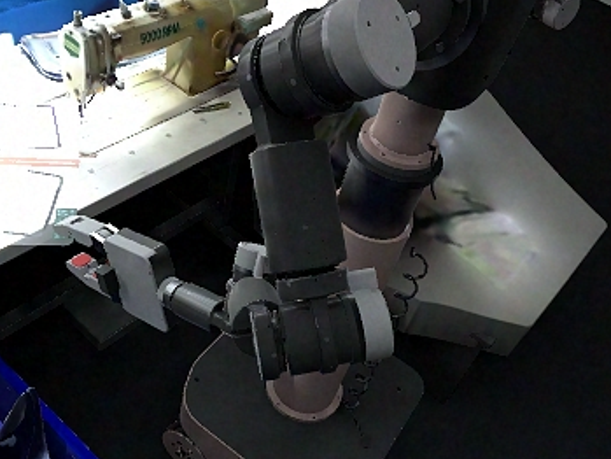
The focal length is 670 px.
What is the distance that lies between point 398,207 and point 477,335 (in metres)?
0.764

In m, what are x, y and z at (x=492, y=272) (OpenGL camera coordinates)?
(0.500, -0.115, -1.812)

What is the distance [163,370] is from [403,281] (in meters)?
0.717

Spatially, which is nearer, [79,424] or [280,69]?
[280,69]

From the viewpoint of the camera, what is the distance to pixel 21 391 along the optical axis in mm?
1104

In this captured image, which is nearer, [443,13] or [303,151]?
[303,151]

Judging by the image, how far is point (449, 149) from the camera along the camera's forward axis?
1.914 m

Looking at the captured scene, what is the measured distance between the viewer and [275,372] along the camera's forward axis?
25.84 inches

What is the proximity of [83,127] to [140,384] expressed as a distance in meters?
0.774

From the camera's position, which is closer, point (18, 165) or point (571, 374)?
point (18, 165)

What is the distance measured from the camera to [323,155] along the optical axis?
664mm

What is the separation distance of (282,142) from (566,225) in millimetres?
1561

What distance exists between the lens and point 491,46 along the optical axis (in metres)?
0.870

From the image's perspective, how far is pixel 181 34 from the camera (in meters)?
1.414

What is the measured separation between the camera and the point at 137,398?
179.0 cm

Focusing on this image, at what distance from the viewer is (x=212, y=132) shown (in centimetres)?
148.0

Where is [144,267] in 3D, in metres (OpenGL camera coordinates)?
(-0.237, -0.055, -0.970)
